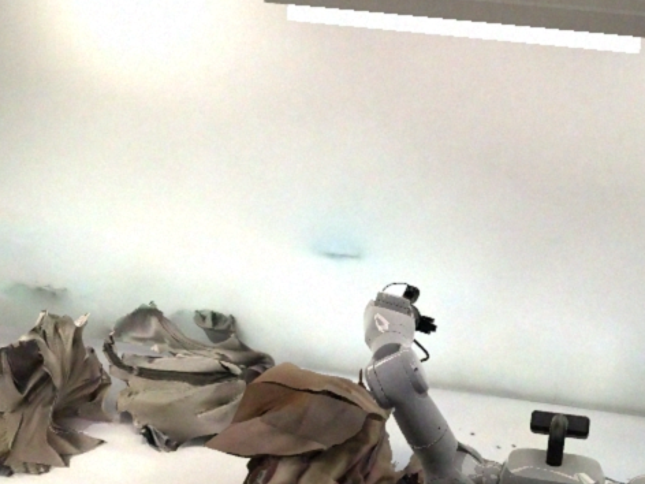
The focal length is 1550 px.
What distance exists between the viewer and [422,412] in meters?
3.17

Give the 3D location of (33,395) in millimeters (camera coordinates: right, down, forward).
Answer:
(-767, 408, 4126)

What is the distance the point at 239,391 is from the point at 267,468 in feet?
1.94

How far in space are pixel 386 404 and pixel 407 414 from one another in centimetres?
5.1

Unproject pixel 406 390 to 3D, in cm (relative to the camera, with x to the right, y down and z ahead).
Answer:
(17.1, 30.1, 314.3)

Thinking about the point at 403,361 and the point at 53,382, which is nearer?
the point at 403,361

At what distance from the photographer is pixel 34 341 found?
13.565 feet

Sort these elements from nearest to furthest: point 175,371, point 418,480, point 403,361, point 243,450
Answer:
point 403,361 < point 243,450 < point 418,480 < point 175,371

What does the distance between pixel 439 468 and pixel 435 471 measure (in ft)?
0.04

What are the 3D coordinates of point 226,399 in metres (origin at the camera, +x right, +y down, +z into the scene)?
(-0.267, 0.437, 4.297)

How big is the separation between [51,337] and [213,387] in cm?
46.8

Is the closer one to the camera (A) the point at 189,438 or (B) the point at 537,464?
(B) the point at 537,464

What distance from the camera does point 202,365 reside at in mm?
4274

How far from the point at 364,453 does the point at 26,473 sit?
0.89 m

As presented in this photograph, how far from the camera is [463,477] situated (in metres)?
3.24

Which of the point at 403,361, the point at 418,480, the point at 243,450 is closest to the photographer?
the point at 403,361

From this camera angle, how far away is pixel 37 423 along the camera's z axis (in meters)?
4.18

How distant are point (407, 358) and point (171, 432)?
1.28 meters

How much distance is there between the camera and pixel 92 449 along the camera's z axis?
13.716 ft

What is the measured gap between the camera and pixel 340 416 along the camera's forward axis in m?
3.74

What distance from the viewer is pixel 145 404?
4.36 metres

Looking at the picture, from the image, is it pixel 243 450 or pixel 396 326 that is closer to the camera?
pixel 396 326

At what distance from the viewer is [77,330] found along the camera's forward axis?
430.3 cm
